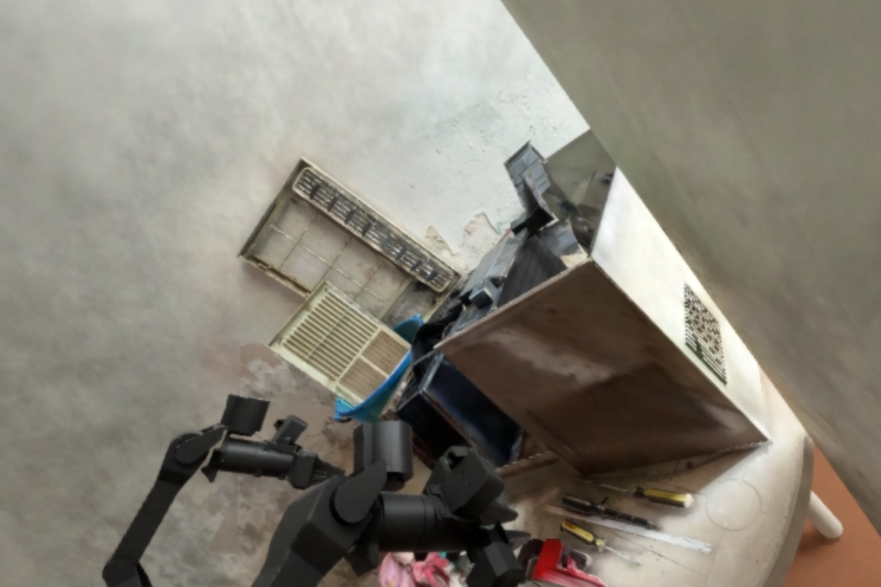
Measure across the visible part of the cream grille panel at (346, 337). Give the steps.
Real span ≈ 21.5 cm
Edge pixels: (314, 379), (366, 311)
Span in pixels = sqrt((366 - 314)^2 + (379 - 311)^2) = 86 px
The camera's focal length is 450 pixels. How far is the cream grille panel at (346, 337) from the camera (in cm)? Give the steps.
Distance from the camera = focal length * real span / span in pixels = 450 * 21.5 / 86 = 112.5 cm
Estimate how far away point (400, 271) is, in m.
1.15
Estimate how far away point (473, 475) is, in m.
0.48
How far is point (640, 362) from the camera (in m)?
0.55
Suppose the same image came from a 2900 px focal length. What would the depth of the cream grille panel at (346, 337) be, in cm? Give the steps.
Distance from the camera = focal length * real span / span in pixels = 2900 * 21.5 / 86 = 725.0 cm
